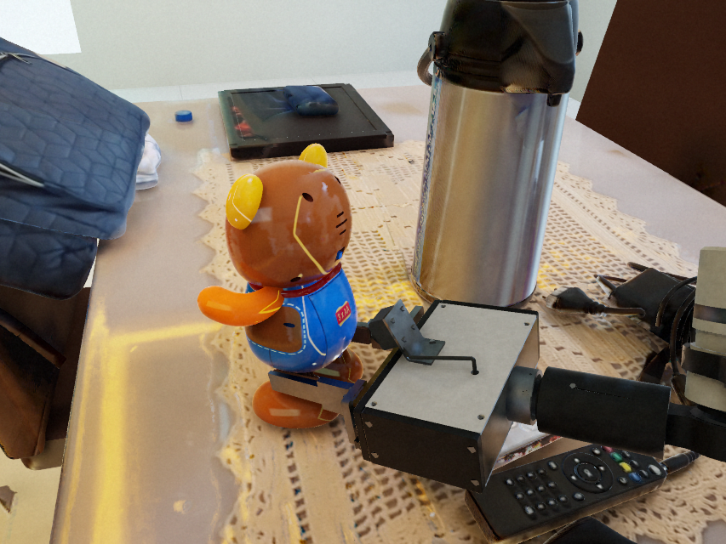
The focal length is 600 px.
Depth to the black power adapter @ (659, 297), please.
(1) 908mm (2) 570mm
2
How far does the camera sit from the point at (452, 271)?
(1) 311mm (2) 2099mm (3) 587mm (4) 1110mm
3
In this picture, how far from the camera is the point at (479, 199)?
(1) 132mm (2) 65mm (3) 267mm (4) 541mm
4
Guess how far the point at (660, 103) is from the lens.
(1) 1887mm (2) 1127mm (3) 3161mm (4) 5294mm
2
